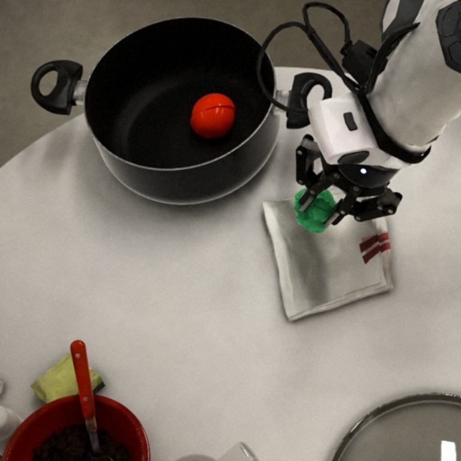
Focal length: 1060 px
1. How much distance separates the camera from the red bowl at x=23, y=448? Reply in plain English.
The red bowl at x=23, y=448 lies at roughly 1158 millimetres from the camera.
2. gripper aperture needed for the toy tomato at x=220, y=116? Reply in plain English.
The real-world width of the toy tomato at x=220, y=116 is close to 55 millimetres.
